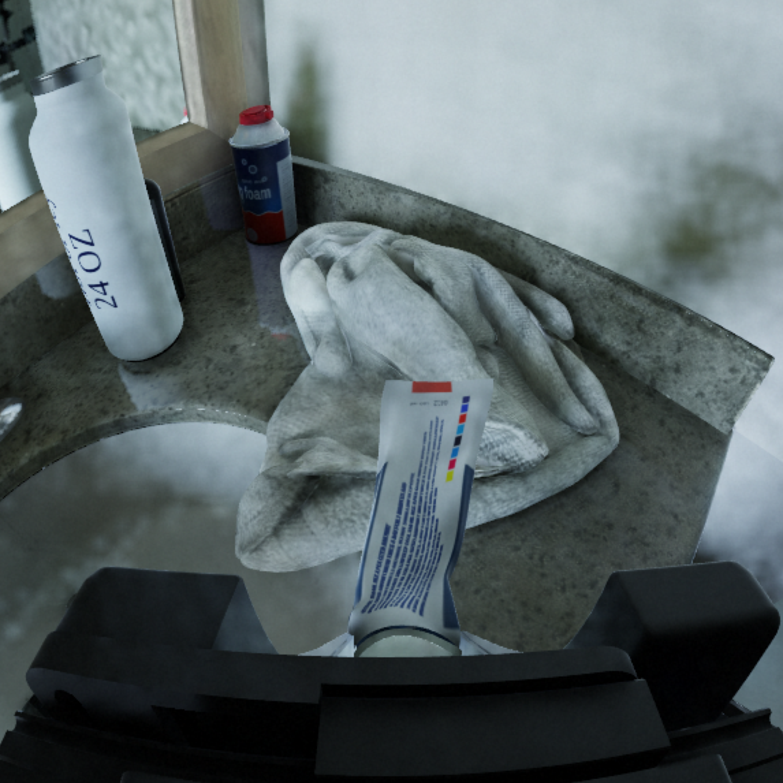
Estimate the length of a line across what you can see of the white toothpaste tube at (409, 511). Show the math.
True span: about 3.5 cm
Endpoints: (371, 507), (467, 519)
Apparent span = sqrt((467 - 371)^2 + (519 - 507)^2) = 97 px
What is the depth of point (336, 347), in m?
0.371
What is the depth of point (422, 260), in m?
0.355
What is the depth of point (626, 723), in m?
0.036
